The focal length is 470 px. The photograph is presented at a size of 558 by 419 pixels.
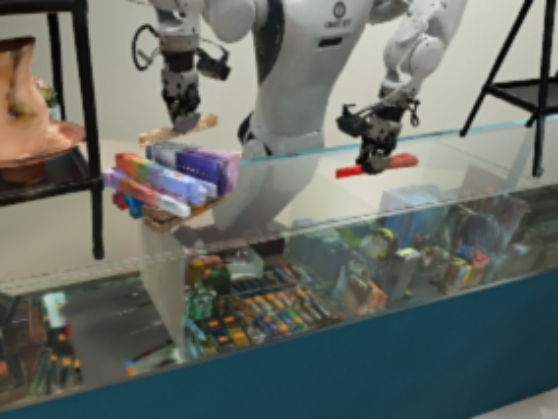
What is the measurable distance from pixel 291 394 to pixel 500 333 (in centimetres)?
70.9

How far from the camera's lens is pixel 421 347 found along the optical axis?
4.512 ft

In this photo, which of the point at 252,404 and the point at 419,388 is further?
the point at 419,388

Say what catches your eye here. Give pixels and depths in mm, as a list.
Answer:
- pink ceramic jug (2, 132): 667 mm
- copper-brown round dish (26, 170): 722 mm
- black rack (543, 101): 1277 mm

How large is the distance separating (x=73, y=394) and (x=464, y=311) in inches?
41.37

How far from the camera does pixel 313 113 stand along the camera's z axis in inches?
59.36

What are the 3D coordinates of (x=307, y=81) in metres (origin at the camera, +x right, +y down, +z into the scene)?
(0.054, -0.340, 1.440)

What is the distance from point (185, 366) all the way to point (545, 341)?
129.0 cm

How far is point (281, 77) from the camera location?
4.634ft

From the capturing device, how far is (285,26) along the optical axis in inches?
51.67

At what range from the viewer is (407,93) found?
3.729 ft

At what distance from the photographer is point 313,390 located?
1227 mm

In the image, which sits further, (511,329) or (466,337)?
(511,329)

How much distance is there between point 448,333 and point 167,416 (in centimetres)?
82.4

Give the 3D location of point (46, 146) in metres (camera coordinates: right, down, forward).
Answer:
(-0.394, -0.106, 0.750)

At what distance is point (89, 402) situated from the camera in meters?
0.866

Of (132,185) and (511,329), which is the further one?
(511,329)

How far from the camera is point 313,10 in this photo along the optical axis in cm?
130.1
